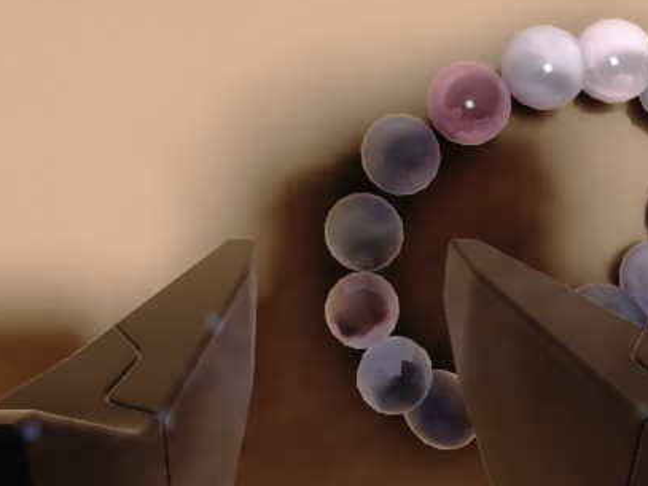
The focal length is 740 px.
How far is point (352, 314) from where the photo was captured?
0.128 meters

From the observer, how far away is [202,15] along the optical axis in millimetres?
127

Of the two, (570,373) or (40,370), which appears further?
(40,370)

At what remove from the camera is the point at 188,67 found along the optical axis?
12.9 cm

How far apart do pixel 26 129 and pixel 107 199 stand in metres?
0.019

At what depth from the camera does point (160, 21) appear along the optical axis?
0.416 ft

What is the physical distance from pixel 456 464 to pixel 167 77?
0.309ft

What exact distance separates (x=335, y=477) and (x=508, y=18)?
0.094m

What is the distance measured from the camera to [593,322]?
0.258 ft

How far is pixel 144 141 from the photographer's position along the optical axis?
133 mm

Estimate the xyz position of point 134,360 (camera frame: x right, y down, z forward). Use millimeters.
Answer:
(-18, 11, 68)

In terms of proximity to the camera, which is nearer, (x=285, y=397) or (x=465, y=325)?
(x=465, y=325)

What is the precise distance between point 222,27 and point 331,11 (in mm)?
19

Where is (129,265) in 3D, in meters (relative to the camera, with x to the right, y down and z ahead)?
(-0.037, 0.004, 0.139)

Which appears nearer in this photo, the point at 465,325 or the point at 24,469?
the point at 24,469

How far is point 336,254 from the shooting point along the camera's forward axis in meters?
0.127

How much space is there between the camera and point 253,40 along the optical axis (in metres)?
0.128

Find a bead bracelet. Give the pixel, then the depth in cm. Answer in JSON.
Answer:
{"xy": [546, 51], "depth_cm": 11.7}
